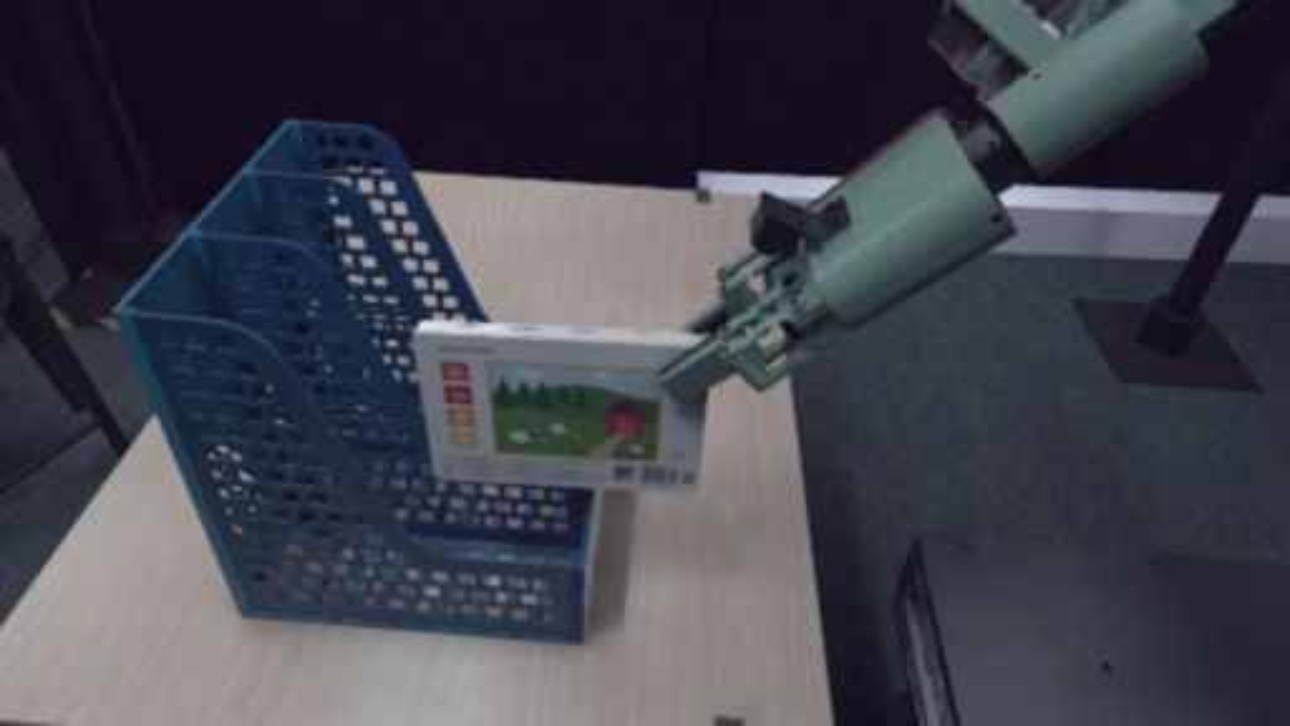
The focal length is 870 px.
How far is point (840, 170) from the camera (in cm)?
234.4
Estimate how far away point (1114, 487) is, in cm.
168.4
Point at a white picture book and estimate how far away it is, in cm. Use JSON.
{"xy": [537, 429], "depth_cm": 55.8}
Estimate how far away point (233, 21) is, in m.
1.93
